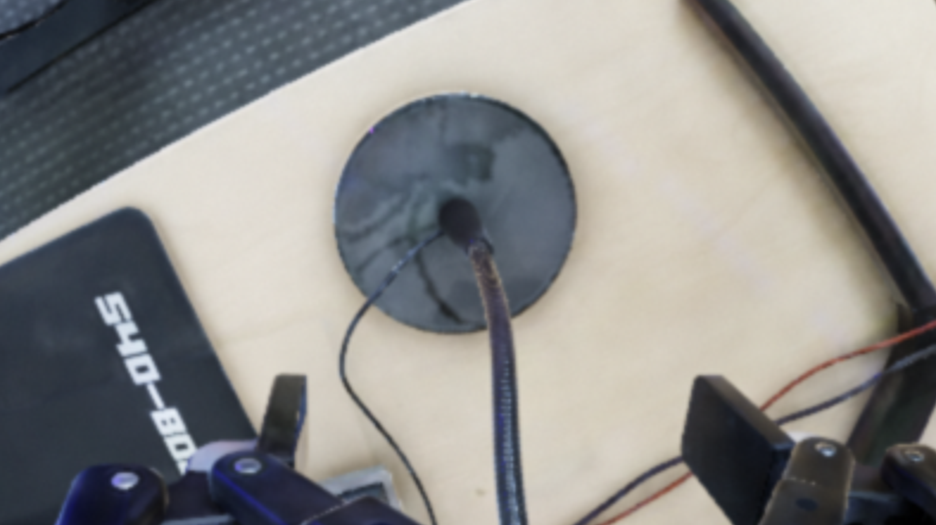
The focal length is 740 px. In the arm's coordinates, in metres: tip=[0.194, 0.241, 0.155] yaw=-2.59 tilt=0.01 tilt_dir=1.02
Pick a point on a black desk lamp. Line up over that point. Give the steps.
Black desk lamp: pixel (431, 146)
Going straight down, the gripper lands at: (426, 226)
Gap right in the picture ≈ 0.000 m
Gap up in the picture ≈ 0.039 m
Picture right, in the arm's axes = (cos(yaw), sin(yaw)) = (cos(-2.59), sin(-2.59)) = (-0.852, -0.524)
Picture up, in the arm's axes = (-sin(yaw), cos(yaw)) = (0.524, -0.852)
Move = gap right * picture right + gap up * picture up = 0.000 * (-0.852, -0.524) + 0.039 * (0.524, -0.852) = (0.020, -0.033) m
New position = tip + move = (0.194, 0.241) + (0.020, -0.033) = (0.214, 0.208) m
Length of the move = sqrt(0.020^2 + (-0.033)^2) = 0.039 m
Lined up before the move (within 0.02 m)? 0.039 >= 0.02, so no
